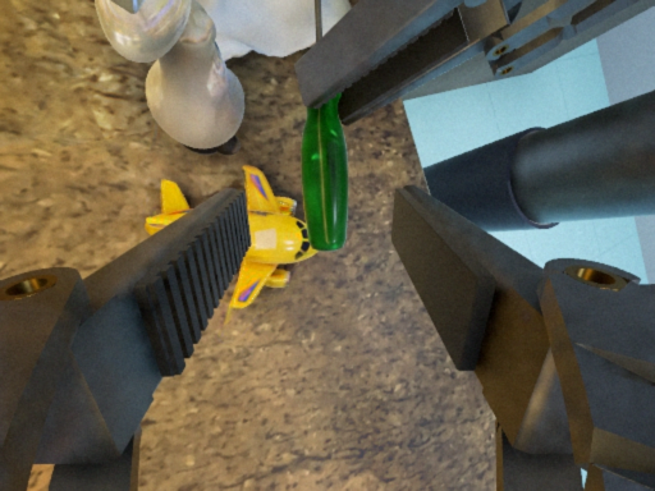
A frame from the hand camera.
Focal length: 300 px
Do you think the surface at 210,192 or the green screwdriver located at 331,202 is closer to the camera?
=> green screwdriver located at 331,202
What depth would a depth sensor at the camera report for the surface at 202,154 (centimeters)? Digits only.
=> 25.1
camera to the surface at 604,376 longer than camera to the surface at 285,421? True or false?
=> false
